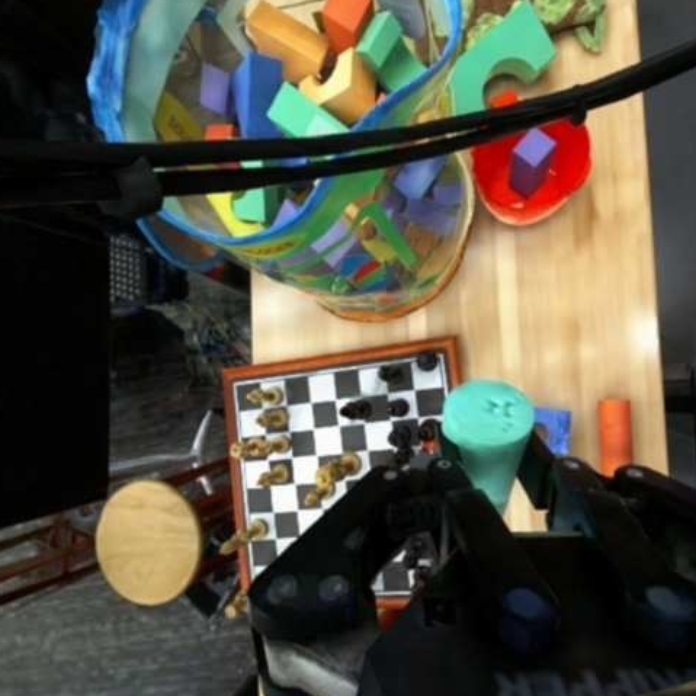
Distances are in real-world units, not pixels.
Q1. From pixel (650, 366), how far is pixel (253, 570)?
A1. approx. 638 mm

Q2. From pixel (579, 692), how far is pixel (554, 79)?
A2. approx. 687 mm

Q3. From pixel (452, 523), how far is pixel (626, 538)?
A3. approx. 40 mm

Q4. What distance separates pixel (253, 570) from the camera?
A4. approx. 546 mm

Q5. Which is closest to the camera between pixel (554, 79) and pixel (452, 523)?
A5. pixel (452, 523)

